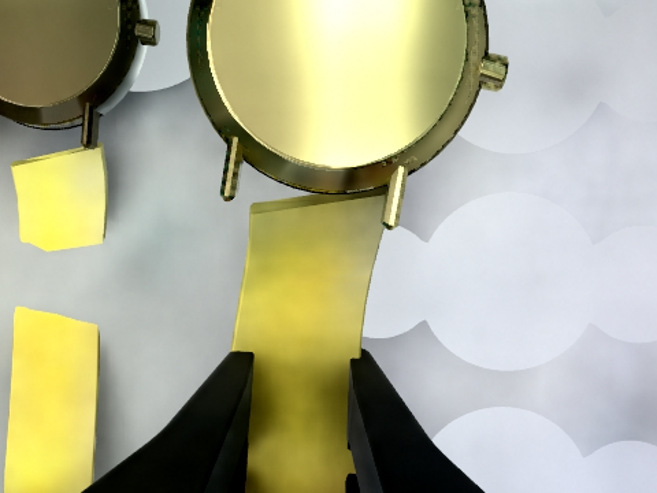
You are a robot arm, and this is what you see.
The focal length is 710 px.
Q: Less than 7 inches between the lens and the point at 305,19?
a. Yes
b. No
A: a
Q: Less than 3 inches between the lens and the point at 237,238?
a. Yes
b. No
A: b
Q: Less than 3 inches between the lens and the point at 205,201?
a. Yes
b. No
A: b
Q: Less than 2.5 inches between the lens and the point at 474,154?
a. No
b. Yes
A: a
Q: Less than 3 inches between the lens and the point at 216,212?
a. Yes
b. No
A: b
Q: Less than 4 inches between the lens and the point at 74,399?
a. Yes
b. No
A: b
